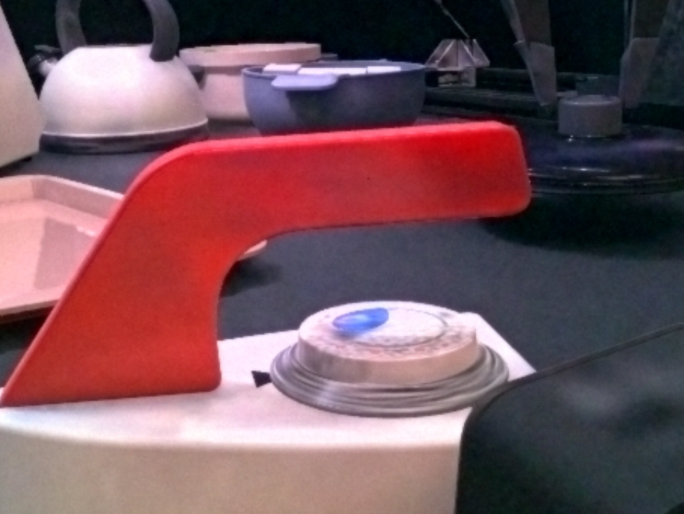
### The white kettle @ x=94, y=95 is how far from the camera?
Relative to the camera, the white kettle @ x=94, y=95 sits at a depth of 652 millimetres.

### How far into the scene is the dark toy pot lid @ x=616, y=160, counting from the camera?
The dark toy pot lid @ x=616, y=160 lies at roughly 390 millimetres from the camera.

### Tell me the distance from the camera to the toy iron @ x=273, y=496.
Seen from the camera, the toy iron @ x=273, y=496 lies at a depth of 172 millimetres.

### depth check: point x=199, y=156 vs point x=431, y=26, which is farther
Of the pair point x=199, y=156 and point x=431, y=26, the one farther out is point x=431, y=26.

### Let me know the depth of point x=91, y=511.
The camera is separated from point x=91, y=511 by 175 millimetres.

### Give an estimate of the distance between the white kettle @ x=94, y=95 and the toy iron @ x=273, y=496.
The white kettle @ x=94, y=95 and the toy iron @ x=273, y=496 are 526 millimetres apart.

